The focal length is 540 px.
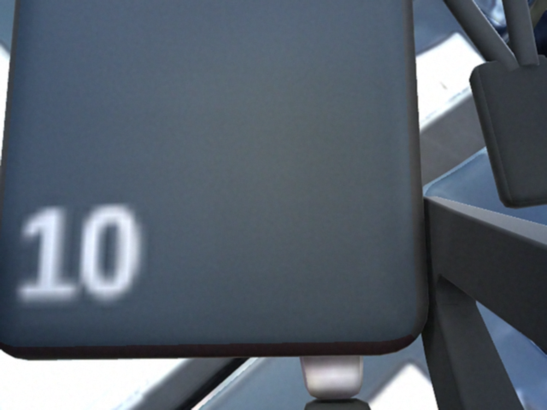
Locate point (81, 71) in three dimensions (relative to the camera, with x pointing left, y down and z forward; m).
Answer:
(0.031, -0.021, 0.087)

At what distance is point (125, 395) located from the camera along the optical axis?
1.389 ft

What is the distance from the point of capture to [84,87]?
0.282ft

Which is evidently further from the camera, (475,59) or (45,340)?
(475,59)

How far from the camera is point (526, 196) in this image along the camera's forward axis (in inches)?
3.54

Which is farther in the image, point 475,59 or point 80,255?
point 475,59

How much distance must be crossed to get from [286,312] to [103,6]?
0.06 metres

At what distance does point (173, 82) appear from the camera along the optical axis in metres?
0.09

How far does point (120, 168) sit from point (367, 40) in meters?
0.04

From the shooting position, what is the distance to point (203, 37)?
86mm

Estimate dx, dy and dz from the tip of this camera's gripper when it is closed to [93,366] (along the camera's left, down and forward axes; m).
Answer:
(0.133, 0.124, 0.340)

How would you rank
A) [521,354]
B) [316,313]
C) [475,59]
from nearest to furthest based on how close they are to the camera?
[316,313], [521,354], [475,59]

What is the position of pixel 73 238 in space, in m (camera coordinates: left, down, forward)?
(0.030, 0.005, 0.082)

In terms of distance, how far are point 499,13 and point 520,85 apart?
0.65 meters

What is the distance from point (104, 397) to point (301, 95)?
403 mm

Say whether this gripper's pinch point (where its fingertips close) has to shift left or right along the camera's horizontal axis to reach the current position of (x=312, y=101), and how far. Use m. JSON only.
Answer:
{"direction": "right", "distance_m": 0.017}

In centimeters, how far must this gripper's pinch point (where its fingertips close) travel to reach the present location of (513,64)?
6.0

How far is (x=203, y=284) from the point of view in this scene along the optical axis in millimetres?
79

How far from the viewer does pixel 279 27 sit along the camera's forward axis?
0.09 m

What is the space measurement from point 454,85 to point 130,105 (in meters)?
0.59

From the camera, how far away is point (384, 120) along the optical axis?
8.1 cm

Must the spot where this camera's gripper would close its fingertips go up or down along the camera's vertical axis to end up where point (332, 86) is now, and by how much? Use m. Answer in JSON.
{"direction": "up", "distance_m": 0.024}

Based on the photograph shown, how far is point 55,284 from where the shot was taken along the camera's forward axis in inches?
3.18

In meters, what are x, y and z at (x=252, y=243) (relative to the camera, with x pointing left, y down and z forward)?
(0.003, 0.006, 0.079)

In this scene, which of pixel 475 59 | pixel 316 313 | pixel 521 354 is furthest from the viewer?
pixel 475 59

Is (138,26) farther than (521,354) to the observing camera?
No

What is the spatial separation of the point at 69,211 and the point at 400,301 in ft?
0.17
